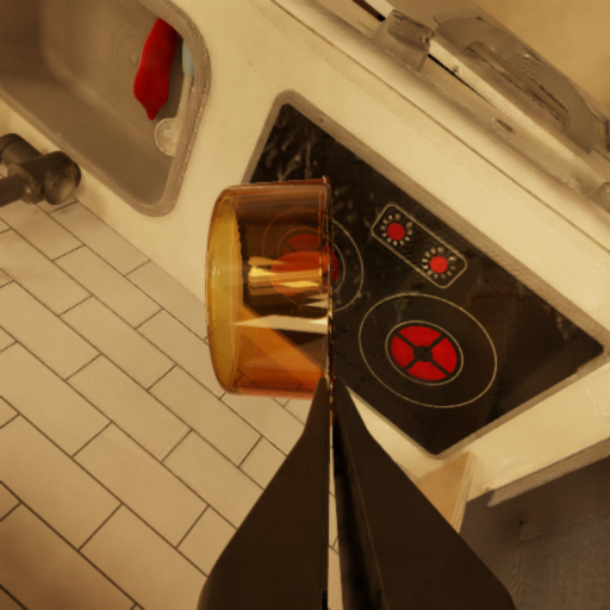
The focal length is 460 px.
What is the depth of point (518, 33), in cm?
77.8
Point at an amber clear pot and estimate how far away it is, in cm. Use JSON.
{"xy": [248, 274], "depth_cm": 13.5}
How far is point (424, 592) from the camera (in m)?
0.07
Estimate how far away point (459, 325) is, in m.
0.33
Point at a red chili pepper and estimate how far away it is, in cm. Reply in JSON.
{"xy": [160, 36], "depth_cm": 38.1}
